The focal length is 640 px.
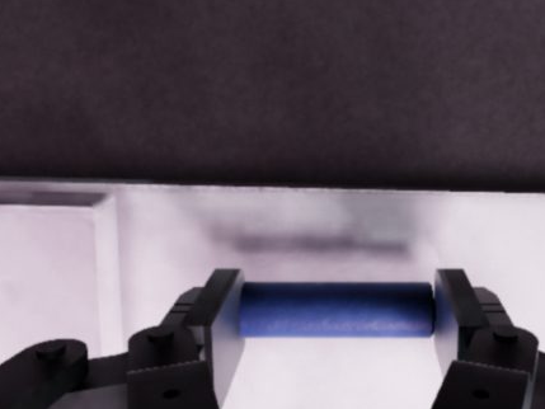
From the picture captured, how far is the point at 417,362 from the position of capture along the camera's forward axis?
0.611ft

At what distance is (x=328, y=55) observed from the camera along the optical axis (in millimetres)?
174

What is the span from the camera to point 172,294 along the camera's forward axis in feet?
0.625

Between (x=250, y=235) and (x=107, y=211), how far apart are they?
3.9cm

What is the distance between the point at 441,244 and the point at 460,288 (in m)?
0.032

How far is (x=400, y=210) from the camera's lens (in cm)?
17.5

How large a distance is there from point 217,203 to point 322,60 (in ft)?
0.161

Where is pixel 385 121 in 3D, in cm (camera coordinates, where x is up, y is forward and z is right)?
(2.3, 17.6, 3.2)

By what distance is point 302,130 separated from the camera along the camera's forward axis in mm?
180

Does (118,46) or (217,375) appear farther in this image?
(118,46)

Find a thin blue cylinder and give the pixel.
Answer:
[259, 314]

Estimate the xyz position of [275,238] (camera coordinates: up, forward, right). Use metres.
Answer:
(-0.009, 0.182, 0.001)

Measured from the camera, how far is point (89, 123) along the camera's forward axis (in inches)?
7.40

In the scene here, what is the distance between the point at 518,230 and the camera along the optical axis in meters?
0.172

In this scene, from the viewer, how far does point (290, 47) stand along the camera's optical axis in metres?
0.175

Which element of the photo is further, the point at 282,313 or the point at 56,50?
the point at 56,50

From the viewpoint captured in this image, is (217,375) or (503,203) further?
(503,203)

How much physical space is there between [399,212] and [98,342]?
8.8 cm
